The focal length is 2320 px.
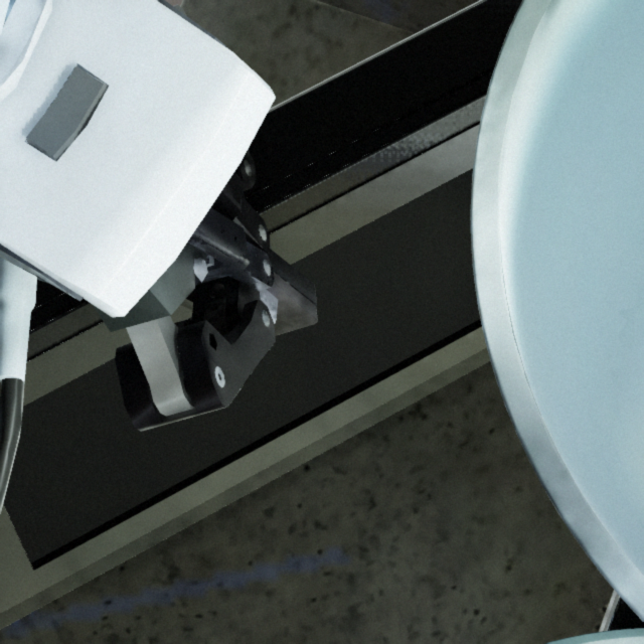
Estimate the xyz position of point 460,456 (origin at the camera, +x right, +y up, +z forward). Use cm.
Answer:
(5.8, -5.6, 96.9)

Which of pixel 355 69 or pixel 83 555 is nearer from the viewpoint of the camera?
pixel 355 69

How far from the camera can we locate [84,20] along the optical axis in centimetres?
51.3

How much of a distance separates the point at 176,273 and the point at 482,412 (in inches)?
14.65

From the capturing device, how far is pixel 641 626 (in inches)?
25.57

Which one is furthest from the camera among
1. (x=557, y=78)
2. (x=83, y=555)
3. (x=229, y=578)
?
(x=229, y=578)

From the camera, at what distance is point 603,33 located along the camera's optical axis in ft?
2.045

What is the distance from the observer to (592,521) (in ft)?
1.733

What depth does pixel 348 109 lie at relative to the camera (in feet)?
2.343

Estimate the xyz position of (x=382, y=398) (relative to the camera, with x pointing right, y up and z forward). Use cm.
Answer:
(2.4, -3.1, 91.9)

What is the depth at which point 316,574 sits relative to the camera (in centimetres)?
95.0

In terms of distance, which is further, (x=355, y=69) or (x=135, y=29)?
(x=355, y=69)

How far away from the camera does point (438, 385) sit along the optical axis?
3.103ft

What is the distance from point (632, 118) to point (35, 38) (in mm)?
202

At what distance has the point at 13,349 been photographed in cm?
54.8

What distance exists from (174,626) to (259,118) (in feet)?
1.514

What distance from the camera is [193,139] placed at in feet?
1.652

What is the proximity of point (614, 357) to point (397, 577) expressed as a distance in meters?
0.327

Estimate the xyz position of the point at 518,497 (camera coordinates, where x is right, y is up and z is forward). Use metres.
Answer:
(0.082, -0.073, 0.962)

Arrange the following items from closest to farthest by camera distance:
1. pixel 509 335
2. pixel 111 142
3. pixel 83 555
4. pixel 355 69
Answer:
1. pixel 111 142
2. pixel 509 335
3. pixel 355 69
4. pixel 83 555

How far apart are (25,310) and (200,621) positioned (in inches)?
16.15

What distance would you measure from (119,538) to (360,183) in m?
0.229

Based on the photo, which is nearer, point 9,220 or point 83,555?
point 9,220
